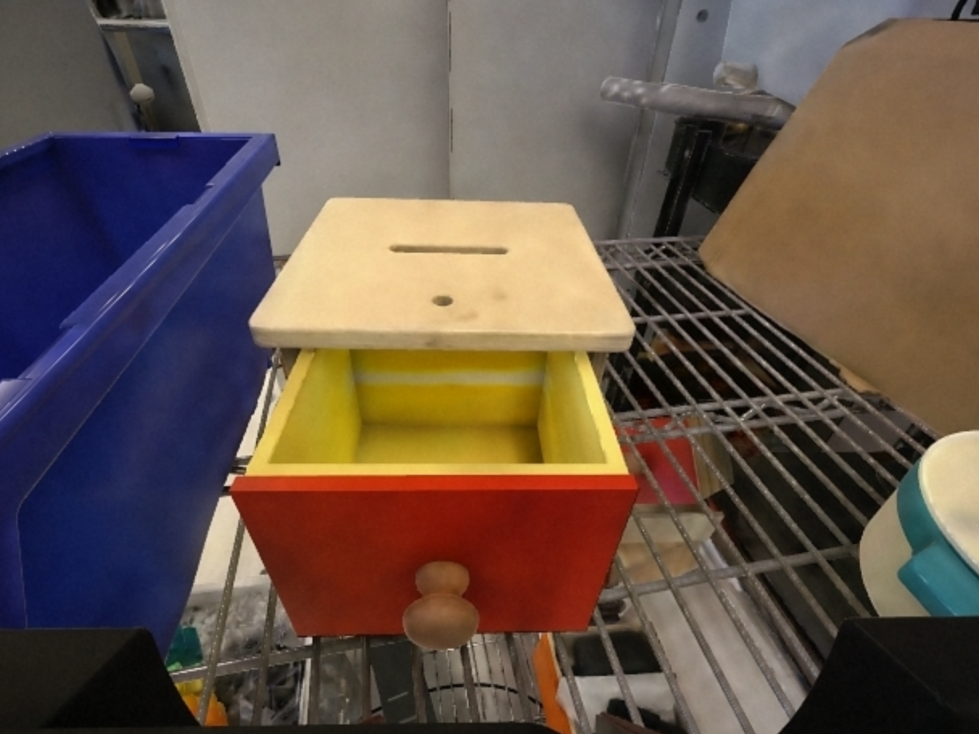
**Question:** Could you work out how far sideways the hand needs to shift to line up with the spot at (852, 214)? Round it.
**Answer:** 29 centimetres right

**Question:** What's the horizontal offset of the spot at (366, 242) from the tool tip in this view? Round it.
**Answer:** 6 centimetres left

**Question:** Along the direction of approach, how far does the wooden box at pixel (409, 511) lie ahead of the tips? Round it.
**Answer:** Approximately 2 centimetres

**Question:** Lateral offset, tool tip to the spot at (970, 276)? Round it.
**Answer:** 31 centimetres right

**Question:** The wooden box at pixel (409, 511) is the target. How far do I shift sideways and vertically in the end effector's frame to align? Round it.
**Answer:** 2 centimetres left, 6 centimetres up

